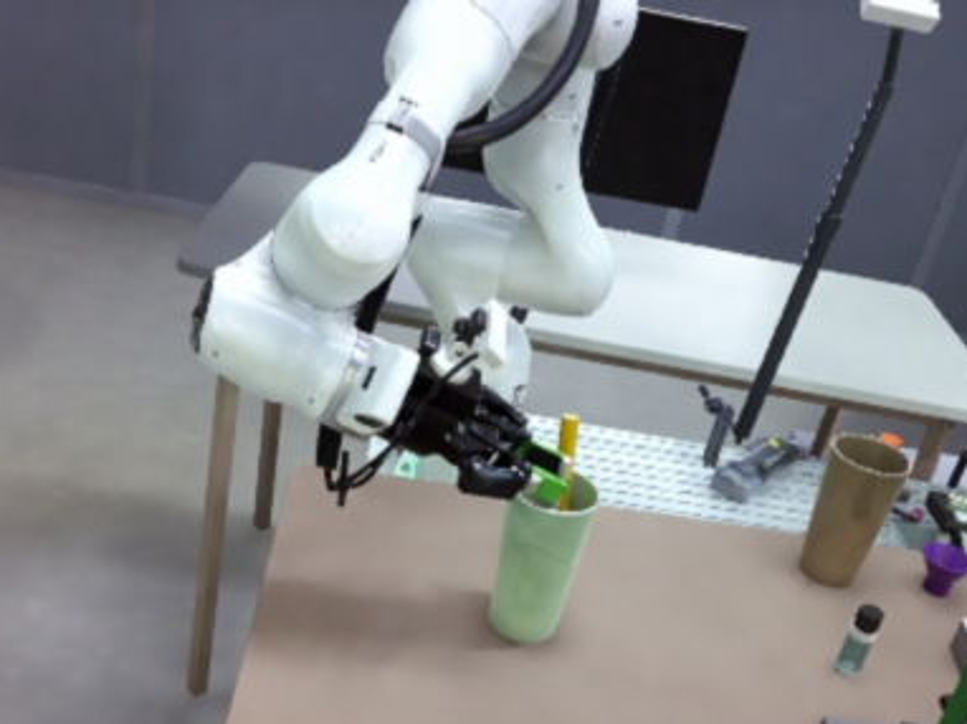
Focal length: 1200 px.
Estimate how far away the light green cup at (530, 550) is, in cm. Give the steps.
Real size ≈ 7.7 cm
Edge pixels: (501, 540), (576, 567)
Apparent size = √((576 - 501)² + (567 - 540)²) = 80 px
Distance from the camera = focal length × real size / apparent size = 1200 × 7.7 / 80 = 115.5 cm
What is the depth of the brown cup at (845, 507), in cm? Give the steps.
Real size ≈ 17.6 cm
Edge pixels: (810, 579), (879, 440)
Apparent size = √((879 - 810)² + (579 - 440)²) = 155 px
Distance from the camera = focal length × real size / apparent size = 1200 × 17.6 / 155 = 136.3 cm
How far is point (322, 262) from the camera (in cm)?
93.5
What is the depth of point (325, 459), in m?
1.061
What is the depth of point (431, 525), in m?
1.334
